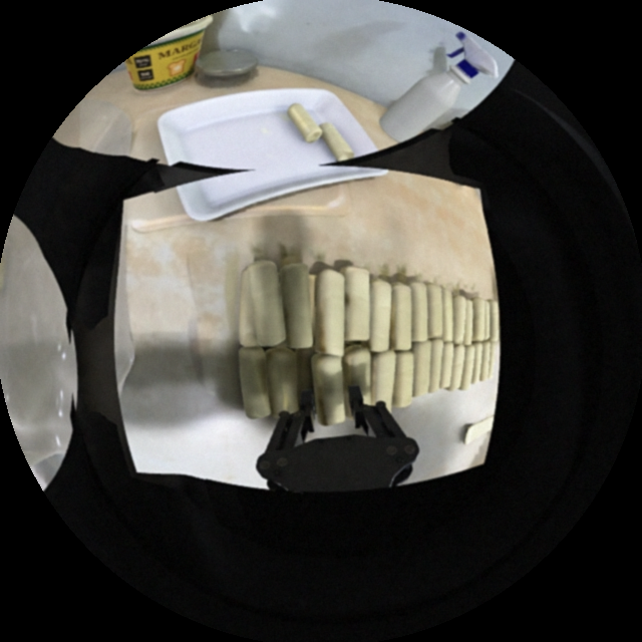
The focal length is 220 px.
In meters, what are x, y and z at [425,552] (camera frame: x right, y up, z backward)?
(0.007, -0.016, -0.008)

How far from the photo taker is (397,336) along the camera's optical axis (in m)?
0.21

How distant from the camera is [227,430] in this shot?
0.608 feet

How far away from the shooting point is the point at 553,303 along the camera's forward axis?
0.01 meters

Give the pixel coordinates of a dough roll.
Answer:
(332, 406)

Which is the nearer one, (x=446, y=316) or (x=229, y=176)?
(x=229, y=176)

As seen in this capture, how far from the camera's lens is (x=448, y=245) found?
0.31m

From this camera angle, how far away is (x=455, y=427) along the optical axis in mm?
315

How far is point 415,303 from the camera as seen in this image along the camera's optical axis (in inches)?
8.48

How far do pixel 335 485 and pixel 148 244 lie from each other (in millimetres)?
240

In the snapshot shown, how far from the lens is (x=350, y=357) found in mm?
187

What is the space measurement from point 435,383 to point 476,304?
14.0 centimetres

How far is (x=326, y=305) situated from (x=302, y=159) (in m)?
0.18

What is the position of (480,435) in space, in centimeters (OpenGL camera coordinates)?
(35.1, -25.2, -35.9)

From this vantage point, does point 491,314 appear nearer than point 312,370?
No

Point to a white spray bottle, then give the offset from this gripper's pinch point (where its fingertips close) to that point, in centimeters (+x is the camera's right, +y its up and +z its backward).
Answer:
(417, 110), offset (13.8, 37.5, -3.7)

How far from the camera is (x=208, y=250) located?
0.18 metres

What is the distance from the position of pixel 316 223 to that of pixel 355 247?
0.170 feet

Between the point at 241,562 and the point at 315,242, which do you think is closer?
the point at 241,562
